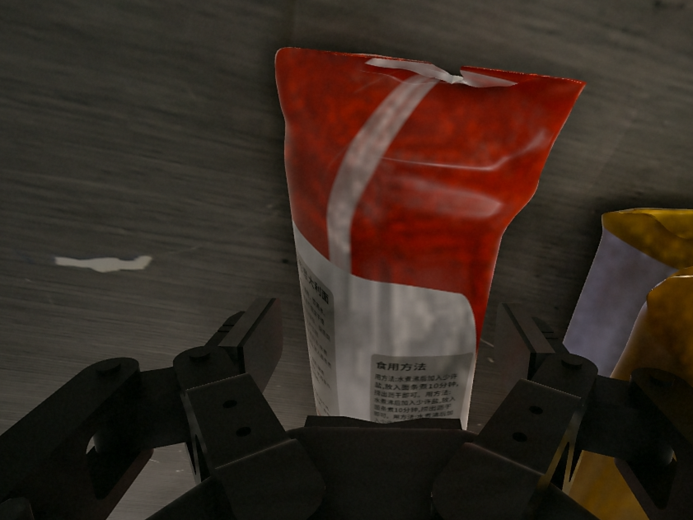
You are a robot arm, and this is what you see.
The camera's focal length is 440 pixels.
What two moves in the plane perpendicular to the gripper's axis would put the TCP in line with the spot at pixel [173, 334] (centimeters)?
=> left: 9.0, then down: 1.7
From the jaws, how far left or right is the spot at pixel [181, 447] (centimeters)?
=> left: 12.1
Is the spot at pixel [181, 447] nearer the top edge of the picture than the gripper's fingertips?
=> nope
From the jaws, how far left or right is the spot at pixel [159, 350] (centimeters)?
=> left: 10.0
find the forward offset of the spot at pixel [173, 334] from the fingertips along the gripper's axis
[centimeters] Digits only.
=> 2.6
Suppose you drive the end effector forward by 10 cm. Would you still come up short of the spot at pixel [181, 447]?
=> nope
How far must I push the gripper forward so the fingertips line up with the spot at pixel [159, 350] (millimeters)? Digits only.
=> 30
